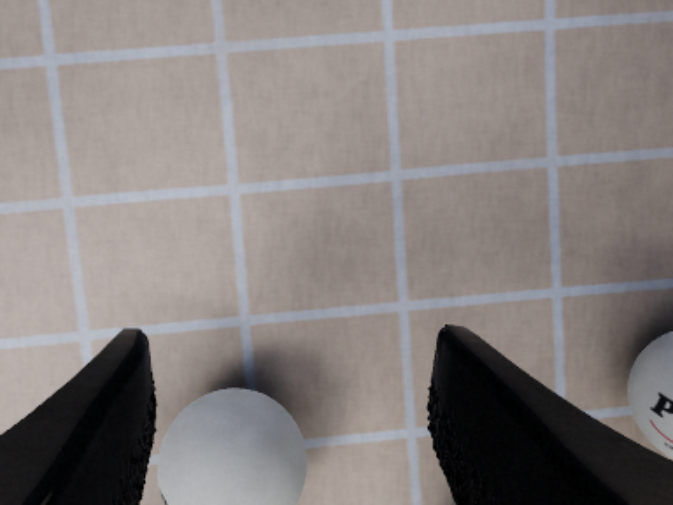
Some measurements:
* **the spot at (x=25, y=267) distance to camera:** 16.4 cm
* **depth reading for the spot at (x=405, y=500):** 18.5 cm
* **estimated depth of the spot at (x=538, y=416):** 8.3 cm
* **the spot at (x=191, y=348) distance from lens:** 17.2 cm
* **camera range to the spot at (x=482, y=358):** 9.9 cm
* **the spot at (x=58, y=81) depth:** 16.1 cm
